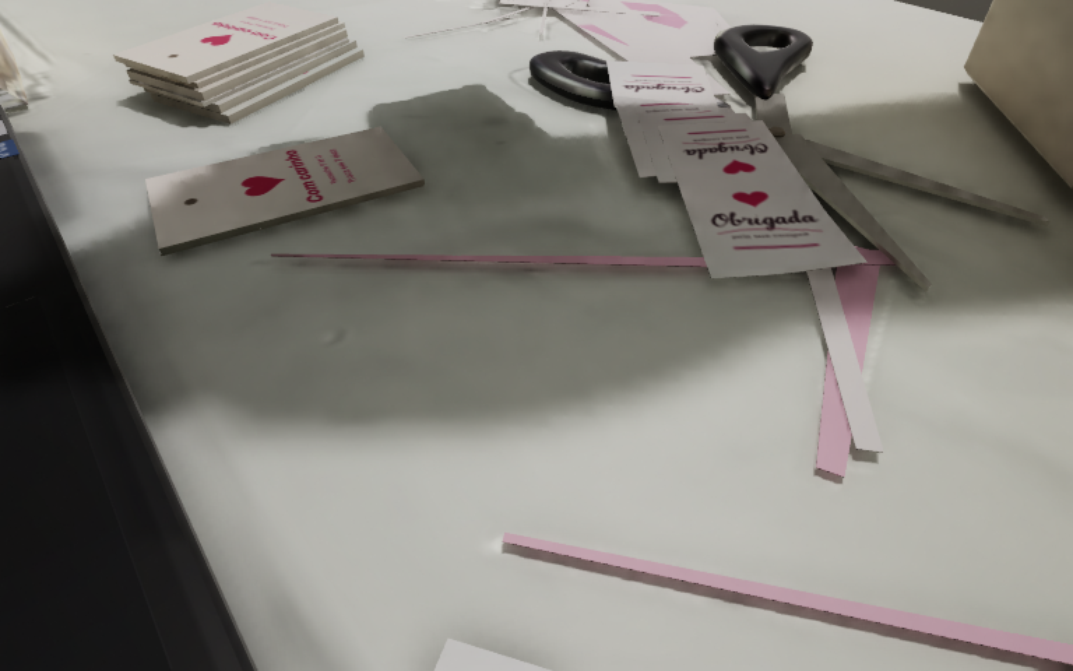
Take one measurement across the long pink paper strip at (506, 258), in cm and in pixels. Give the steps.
Actual span: about 13.5 cm
Edges: (271, 255), (705, 262)
Span in pixels = sqrt((705 - 271)^2 + (262 - 255)^2) = 434 px
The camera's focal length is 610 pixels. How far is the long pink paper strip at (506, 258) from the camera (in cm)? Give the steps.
Depth = focal length * actual span / span in pixels = 610 * 13.5 / 434 = 19.0 cm
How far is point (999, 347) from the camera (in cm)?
16.5
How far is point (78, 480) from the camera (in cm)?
11.9
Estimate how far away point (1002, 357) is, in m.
0.163
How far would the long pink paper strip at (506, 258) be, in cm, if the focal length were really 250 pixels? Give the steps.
Depth = focal length * actual span / span in pixels = 250 * 13.5 / 434 = 7.8 cm
